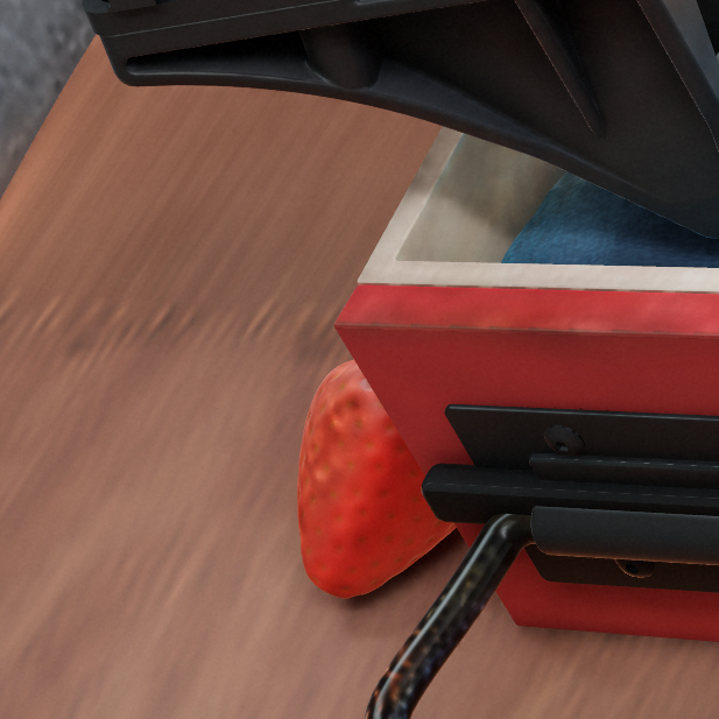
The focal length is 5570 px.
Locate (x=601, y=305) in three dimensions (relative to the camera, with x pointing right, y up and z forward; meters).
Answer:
(0.043, 0.010, 0.987)

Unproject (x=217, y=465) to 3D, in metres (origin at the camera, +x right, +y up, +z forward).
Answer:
(-0.029, -0.022, 1.142)

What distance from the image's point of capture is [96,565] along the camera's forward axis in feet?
3.73

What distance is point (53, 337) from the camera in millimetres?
1195

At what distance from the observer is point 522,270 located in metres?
1.00

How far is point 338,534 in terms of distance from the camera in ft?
3.54

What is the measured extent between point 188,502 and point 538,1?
209 millimetres

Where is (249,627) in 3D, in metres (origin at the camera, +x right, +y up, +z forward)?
(-0.022, -0.053, 1.103)

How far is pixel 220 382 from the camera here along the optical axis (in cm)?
116.0

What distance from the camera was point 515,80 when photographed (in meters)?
0.99

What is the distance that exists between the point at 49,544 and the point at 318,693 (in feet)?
0.30

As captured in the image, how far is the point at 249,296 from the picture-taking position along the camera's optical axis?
3.860 feet

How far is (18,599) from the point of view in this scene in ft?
3.74

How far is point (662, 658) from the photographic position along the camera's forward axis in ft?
3.44
